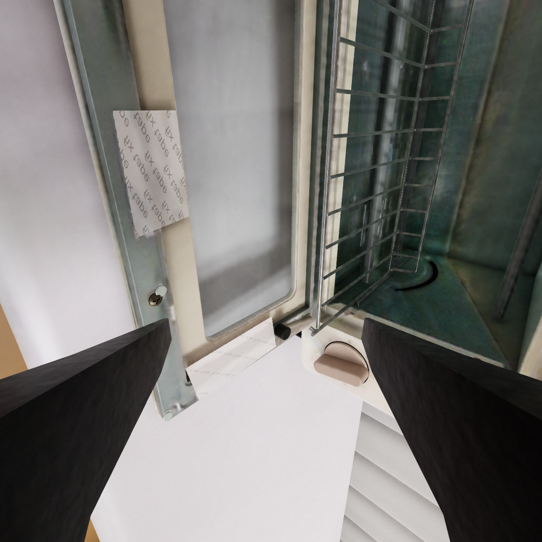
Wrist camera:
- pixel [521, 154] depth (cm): 30
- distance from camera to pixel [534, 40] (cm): 27
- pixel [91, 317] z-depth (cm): 16
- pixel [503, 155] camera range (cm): 31
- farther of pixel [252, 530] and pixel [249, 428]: pixel [252, 530]
